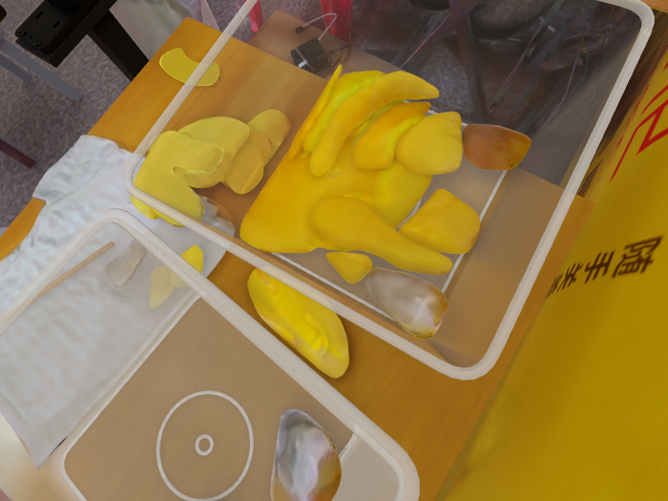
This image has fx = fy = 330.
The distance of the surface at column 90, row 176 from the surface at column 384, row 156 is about 38.4 cm.
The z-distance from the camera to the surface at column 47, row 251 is 41.5 cm.
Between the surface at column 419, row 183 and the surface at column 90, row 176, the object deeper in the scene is the surface at column 90, row 176.
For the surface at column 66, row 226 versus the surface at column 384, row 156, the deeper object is the surface at column 66, row 226.
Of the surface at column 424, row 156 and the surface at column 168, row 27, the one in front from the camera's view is the surface at column 424, row 156.
